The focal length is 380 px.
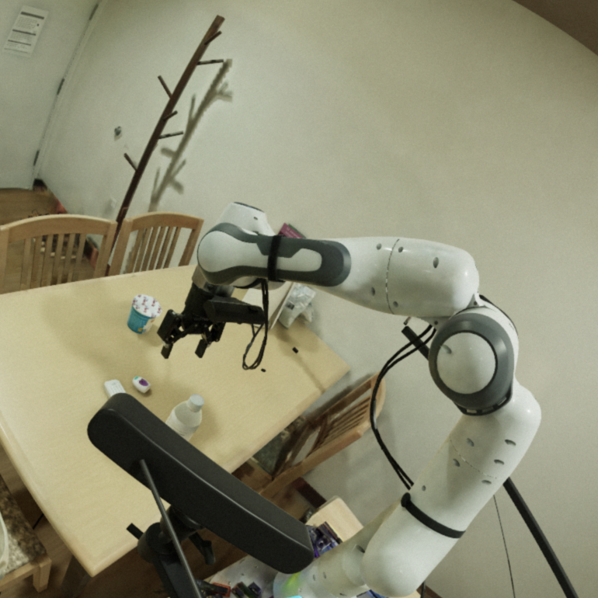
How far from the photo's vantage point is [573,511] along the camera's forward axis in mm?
1268

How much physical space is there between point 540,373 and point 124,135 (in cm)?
252.2

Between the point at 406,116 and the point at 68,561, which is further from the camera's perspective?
the point at 406,116

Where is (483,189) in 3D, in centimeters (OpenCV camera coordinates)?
(70.3, -41.7, 130.3)

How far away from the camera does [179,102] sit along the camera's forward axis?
1828mm

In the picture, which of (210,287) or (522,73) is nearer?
(210,287)

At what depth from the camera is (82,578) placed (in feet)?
2.157

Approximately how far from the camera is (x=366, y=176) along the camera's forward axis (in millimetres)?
1494

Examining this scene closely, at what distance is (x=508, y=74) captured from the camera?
3.808 feet

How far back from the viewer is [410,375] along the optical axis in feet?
5.088

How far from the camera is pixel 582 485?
1.244m

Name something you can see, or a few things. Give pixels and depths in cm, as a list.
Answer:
- chair (189, 220): 169.1 cm

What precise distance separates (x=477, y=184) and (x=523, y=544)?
1.691 metres

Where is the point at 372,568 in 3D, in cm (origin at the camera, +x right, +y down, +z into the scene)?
(10.9, 37.2, 43.2)

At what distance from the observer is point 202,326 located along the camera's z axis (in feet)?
2.500

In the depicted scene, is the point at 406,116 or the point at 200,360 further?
the point at 406,116

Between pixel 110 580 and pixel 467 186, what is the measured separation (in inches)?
78.25

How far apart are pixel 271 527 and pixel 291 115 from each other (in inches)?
65.96
